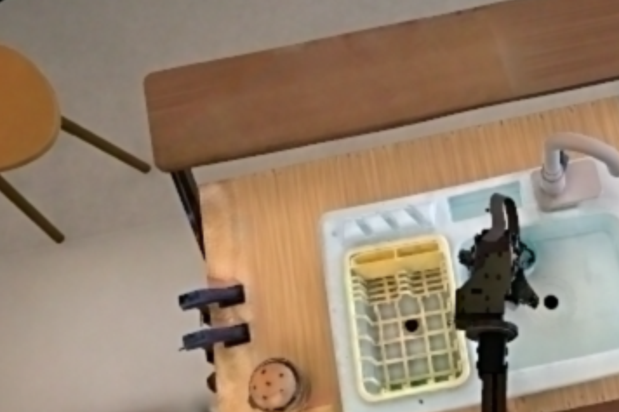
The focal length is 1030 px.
In reality, the brown spotted ball is 0.05 m wide.
Taking depth into account, the brown spotted ball at <277, 378> and the yellow dish rack at <369, 256> are 0.18 m apart.
